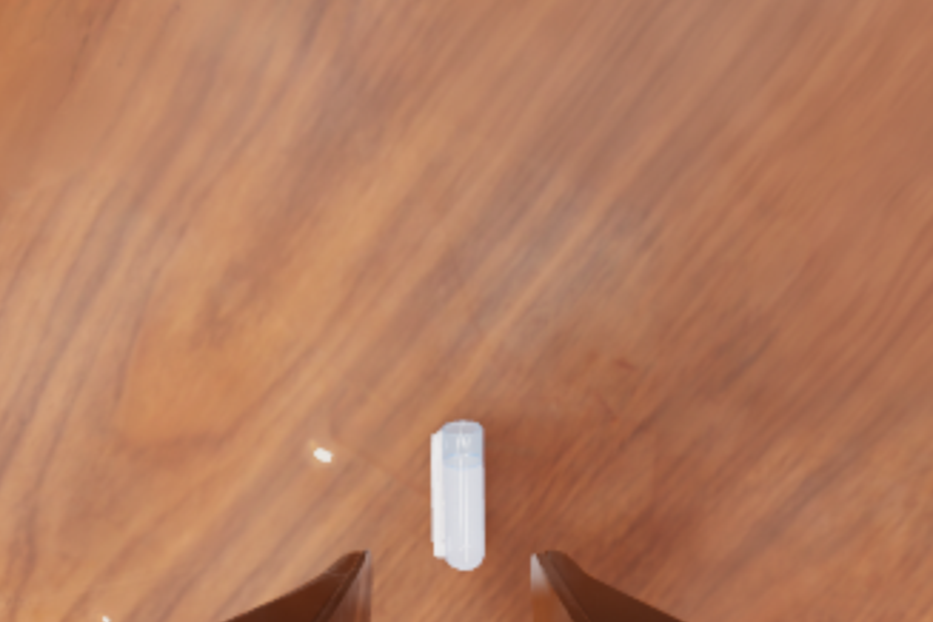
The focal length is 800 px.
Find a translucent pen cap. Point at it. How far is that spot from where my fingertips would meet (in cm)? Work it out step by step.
Where the fingertips would meet: pixel (459, 609), depth ≈ 19.0 cm
Translucent pen cap: pixel (463, 452), depth ≈ 22.3 cm
Forward = object depth − fingertip depth = 22.3 − 19.0 = 3.3 cm
Right of the fingertips ≈ 0.1 cm
Down from the fingertips ≈ -3.2 cm
Straight-line distance = √(forward² + right² + down²) = √(3.3² + 0.1² + (-3.2)²) = 4.6 cm
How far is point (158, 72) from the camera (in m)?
0.213
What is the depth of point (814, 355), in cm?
23.0
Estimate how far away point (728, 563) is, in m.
0.243
